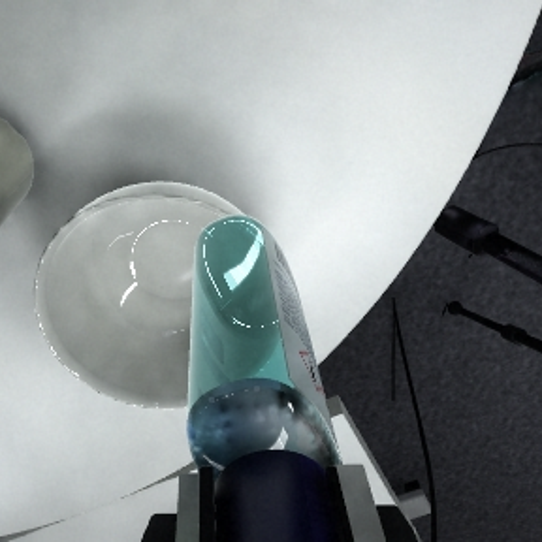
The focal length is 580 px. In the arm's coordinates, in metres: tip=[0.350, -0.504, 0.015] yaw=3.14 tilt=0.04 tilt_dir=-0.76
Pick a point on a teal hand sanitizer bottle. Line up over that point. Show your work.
Teal hand sanitizer bottle: pixel (243, 283)
Spot straight below the gripper: (269, 459)
Offset right in the picture ≈ -0.005 m
Offset up in the picture ≈ 0.026 m
Picture right, in the arm's axes = (cos(yaw), sin(yaw)) = (cos(3.14), sin(3.14)) = (-1.000, 0.002)
Picture up, in the arm's axes = (-sin(yaw), cos(yaw)) = (-0.002, -1.000)
Move = offset right × picture right + offset up × picture up = -0.005 × (-1.000, 0.002) + 0.026 × (-0.002, -1.000) = (0.005, -0.026) m
Target = tip + move = (0.350, -0.504) + (0.005, -0.026) = (0.355, -0.530) m
Distance to move = √(0.005² + (-0.026)²) = 0.026 m
Lined up before moving (within 0.02 m)? 0.026 ≥ 0.02, so no
